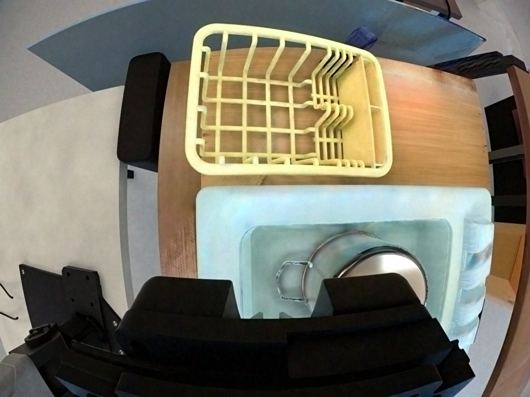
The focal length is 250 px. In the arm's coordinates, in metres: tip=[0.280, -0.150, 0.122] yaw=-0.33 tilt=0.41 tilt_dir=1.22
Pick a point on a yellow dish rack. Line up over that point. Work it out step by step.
Yellow dish rack: at (374, 132)
Where the gripper would land: (269, 284)
Error right in the image ≈ 0.103 m
Error up in the image ≈ 0.140 m
Image right, in the arm's axes = (cos(yaw), sin(yaw)) = (cos(-0.33), sin(-0.33)) = (0.946, -0.324)
Image up, in the arm's axes = (-sin(yaw), cos(yaw)) = (0.324, 0.946)
Move = error right * image right + error up * image up = 0.103 * (0.946, -0.324) + 0.140 * (0.324, 0.946) = (0.143, 0.099) m
Target = tip + move = (0.280, -0.150) + (0.143, 0.099) = (0.423, -0.051) m
Length of the move = sqrt(0.143^2 + 0.099^2) = 0.174 m
Lined up before the move (within 0.02 m)? 0.174 >= 0.02, so no
